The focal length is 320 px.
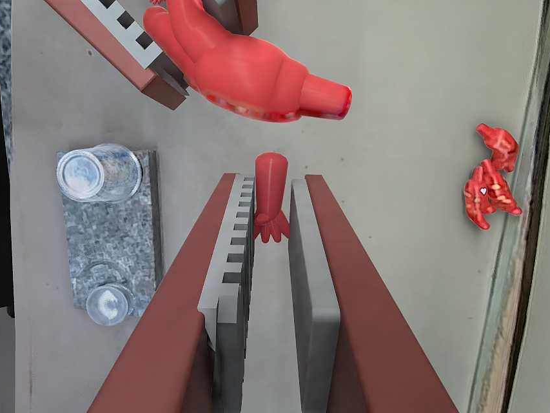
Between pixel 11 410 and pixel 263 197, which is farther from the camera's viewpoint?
pixel 11 410

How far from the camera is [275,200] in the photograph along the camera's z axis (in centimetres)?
7.0

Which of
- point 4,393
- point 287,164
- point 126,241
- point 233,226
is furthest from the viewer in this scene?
point 4,393

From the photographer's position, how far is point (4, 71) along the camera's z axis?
0.724 ft

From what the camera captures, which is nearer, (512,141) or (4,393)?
(512,141)

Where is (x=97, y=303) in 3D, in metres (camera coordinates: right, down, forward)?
(-0.117, 0.064, 0.209)

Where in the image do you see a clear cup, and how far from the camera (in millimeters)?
[99,163], 171 millimeters

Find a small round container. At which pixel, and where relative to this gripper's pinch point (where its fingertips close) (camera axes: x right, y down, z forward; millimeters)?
(108, 312), offset (-109, 68, 136)

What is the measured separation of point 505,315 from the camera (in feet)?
0.76

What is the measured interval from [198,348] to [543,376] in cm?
29.8

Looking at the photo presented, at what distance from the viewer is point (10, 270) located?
64.6cm

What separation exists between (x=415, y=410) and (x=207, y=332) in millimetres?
20

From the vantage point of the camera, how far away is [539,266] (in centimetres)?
21.0

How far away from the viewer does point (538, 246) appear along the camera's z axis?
0.682 ft

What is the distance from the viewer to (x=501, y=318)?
0.765ft

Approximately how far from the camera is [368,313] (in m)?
0.03

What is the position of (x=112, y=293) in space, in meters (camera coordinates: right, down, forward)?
(-0.107, 0.057, 0.208)

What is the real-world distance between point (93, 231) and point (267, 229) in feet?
0.60

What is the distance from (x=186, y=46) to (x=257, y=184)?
0.03 meters
